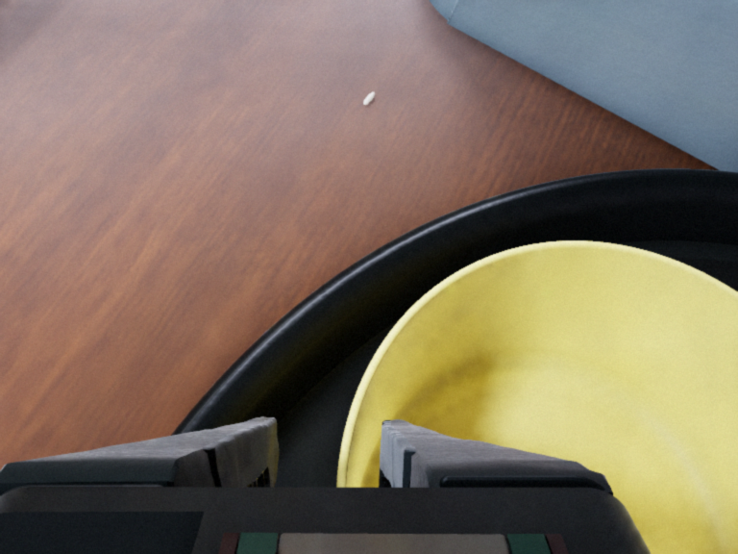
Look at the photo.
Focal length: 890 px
- Looking at this photo, what's the depth of the spot at pixel <346, 455> in cm?
- approx. 16.2 cm
- The spot at pixel <468, 347> vs the spot at pixel <274, 534>: how much deeper into the scene is the first in cm?
- approx. 12.9 cm
- Please determine how far apart the spot at pixel <468, 347> and the spot at pixel <387, 275> are. Give it in cm.
- approx. 2.6 cm
- How far back from the lens is the spot at pixel <518, 381> in cm?
- approx. 22.8 cm
- Where along the depth axis is the spot at pixel <178, 395>, counting from the camera in cm?
- approx. 21.4 cm
- Does the spot at pixel <682, 530> fall at a range of less than 31 cm from the camera?
- yep
- Looking at this photo, what's the depth of the spot at pixel <387, 275> in cm?
- approx. 21.4 cm
